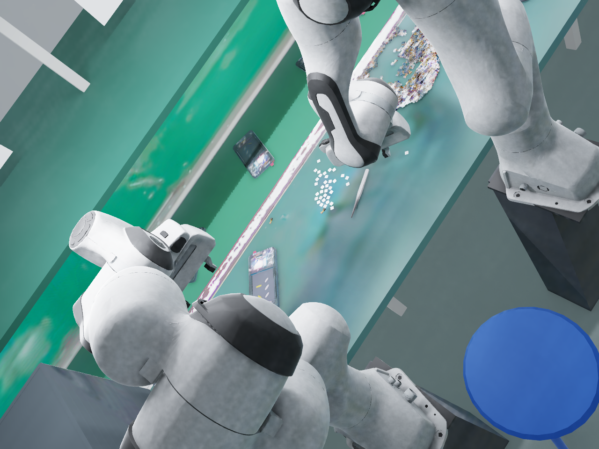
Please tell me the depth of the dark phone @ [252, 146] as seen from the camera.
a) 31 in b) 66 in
b)

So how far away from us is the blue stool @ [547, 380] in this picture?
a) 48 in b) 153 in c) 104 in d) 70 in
a)

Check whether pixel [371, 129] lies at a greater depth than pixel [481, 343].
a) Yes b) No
b)

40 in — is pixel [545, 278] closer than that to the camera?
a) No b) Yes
a)

